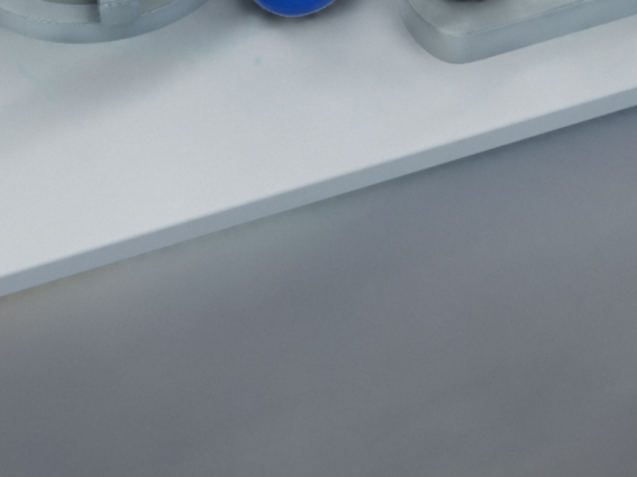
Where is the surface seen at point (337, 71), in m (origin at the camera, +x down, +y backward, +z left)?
(-0.070, -0.771, -0.008)

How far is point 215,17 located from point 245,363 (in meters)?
0.15

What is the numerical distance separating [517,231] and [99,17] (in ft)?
0.67

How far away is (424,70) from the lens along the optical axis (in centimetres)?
77.0

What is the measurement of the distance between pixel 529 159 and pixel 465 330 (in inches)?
4.09

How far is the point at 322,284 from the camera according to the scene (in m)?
0.78

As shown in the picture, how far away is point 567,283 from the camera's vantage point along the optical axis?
2.783ft

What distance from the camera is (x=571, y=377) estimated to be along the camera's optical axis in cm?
90.4

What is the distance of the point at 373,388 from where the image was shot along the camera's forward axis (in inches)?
33.47

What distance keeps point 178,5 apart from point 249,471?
22.2 cm

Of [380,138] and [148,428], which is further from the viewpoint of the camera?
[148,428]

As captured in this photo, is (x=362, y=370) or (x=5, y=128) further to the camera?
(x=362, y=370)

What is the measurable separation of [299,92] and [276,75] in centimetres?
1.4

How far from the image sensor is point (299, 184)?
2.388ft

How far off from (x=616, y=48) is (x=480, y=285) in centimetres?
12.5

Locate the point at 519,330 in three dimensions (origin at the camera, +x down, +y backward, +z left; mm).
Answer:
(43, -860, -94)

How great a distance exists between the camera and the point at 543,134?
76.8 centimetres

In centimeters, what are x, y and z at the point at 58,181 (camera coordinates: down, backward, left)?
(-2.3, -73.4, 10.4)

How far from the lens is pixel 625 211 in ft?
2.71

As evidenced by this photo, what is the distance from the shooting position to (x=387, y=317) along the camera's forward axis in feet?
2.68

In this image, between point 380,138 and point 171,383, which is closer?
point 380,138
